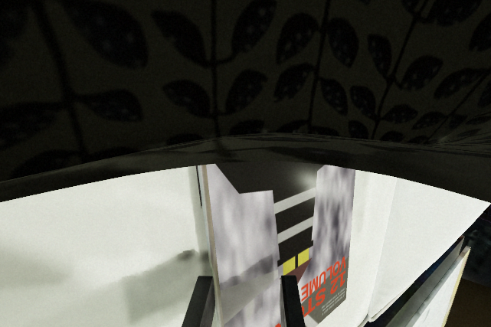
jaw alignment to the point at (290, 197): Right 23 mm; up 37 mm
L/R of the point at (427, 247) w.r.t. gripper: Right
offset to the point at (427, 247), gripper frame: Right 316 mm; down 196 mm; forward 217 mm
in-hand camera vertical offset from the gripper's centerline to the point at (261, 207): Up 38 mm
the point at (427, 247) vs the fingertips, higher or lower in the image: Higher
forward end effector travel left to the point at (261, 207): 11 mm
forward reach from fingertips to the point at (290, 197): 21 mm
